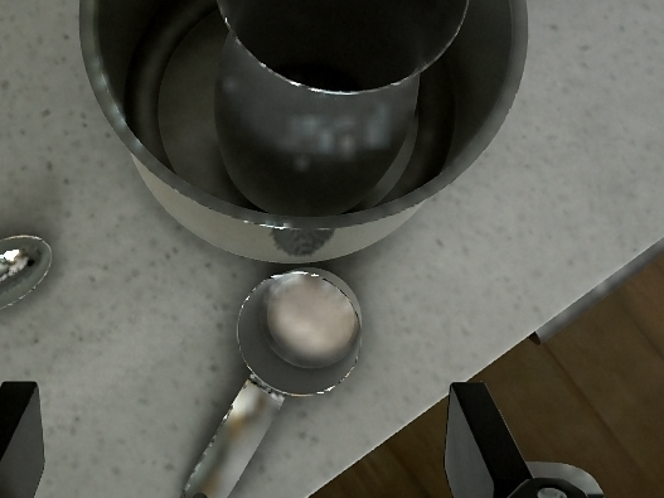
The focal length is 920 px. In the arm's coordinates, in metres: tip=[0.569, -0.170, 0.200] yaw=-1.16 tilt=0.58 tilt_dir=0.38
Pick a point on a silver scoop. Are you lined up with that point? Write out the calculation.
Silver scoop: at (308, 330)
Where the gripper would land: (238, 423)
Offset right in the image: about 0.031 m
Offset up in the image: about 0.041 m
Image right, in the arm's axes = (cos(yaw), sin(yaw)) = (cos(-1.16), sin(-1.16)) = (0.399, -0.917)
Image up, in the arm's axes = (-sin(yaw), cos(yaw)) = (0.917, 0.399)
Move = offset right * image right + offset up * image up = 0.031 * (0.399, -0.917) + 0.041 * (0.917, 0.399) = (0.050, -0.012) m
Goal = tip + move = (0.569, -0.170) + (0.050, -0.012) = (0.619, -0.182) m
Length of the move = sqrt(0.050^2 + (-0.012)^2) = 0.051 m
Lined up (within 0.02 m)? 0.051 >= 0.02, so no
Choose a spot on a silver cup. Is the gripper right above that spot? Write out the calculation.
Silver cup: at (303, 15)
Where the gripper would land: (238, 423)
Offset right in the image: about 0.028 m
Offset up in the image: about 0.174 m
Image right, in the arm's axes = (cos(yaw), sin(yaw)) = (cos(-1.16), sin(-1.16)) = (0.399, -0.917)
Image up, in the arm's axes = (-sin(yaw), cos(yaw)) = (0.917, 0.399)
Move = offset right * image right + offset up * image up = 0.028 * (0.399, -0.917) + 0.174 * (0.917, 0.399) = (0.171, 0.044) m
Goal = tip + move = (0.569, -0.170) + (0.171, 0.044) = (0.740, -0.126) m
Length of the move = sqrt(0.171^2 + 0.044^2) = 0.177 m
Lined up (within 0.02 m)? 0.177 >= 0.02, so no
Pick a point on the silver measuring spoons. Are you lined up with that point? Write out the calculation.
Silver measuring spoons: at (10, 257)
Where the gripper would land: (238, 423)
Offset right in the image: about -0.106 m
Offset up in the image: about 0.075 m
Image right, in the arm's axes = (cos(yaw), sin(yaw)) = (cos(-1.16), sin(-1.16)) = (0.399, -0.917)
Image up, in the arm's axes = (-sin(yaw), cos(yaw)) = (0.917, 0.399)
Move = offset right * image right + offset up * image up = -0.106 * (0.399, -0.917) + 0.075 * (0.917, 0.399) = (0.026, 0.127) m
Goal = tip + move = (0.569, -0.170) + (0.026, 0.127) = (0.595, -0.043) m
Length of the move = sqrt(0.026^2 + 0.127^2) = 0.130 m
Lined up (within 0.02 m)? 0.130 >= 0.02, so no
